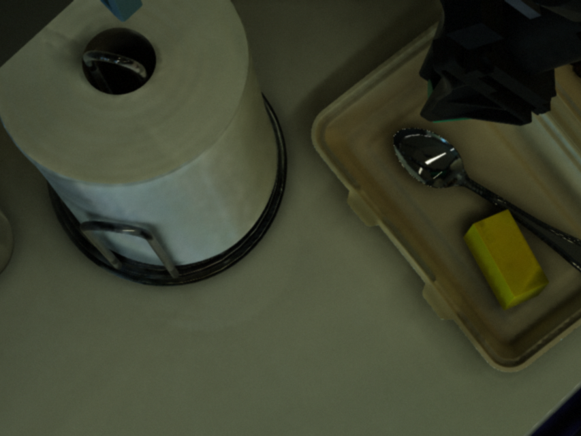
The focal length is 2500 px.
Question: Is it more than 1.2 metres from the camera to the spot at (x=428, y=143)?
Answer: yes

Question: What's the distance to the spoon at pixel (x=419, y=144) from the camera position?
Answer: 1.73 metres

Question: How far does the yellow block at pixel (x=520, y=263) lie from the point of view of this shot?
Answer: 1.69 metres

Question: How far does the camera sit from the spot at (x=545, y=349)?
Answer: 1.68 metres

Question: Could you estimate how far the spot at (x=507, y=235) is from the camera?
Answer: 1.70 metres

